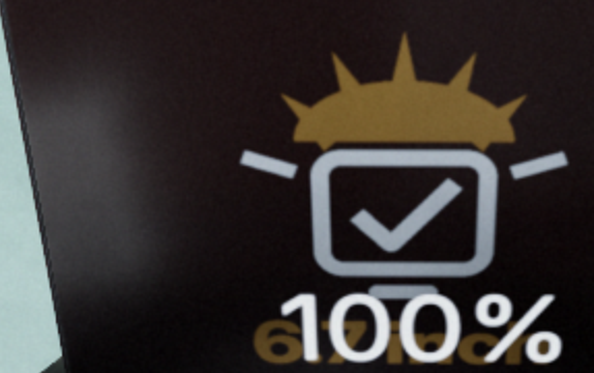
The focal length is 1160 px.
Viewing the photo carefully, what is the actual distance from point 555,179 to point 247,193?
0.030 m

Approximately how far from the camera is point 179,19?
105 millimetres

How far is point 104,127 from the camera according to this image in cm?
11.2

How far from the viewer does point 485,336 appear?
123 mm

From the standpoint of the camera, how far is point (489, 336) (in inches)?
4.83

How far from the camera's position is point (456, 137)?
110mm

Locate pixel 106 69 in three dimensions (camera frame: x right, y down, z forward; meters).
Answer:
(-0.018, -0.011, 0.109)

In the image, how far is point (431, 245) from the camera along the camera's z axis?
0.117 m

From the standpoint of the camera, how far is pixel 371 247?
0.385ft

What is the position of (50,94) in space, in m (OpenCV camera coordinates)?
(-0.023, -0.009, 0.111)

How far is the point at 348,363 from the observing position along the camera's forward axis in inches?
4.96

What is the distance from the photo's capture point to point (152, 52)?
0.107m

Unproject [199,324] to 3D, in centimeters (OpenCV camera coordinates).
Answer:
(-1.0, 1.4, 12.5)

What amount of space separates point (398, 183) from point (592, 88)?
0.021m
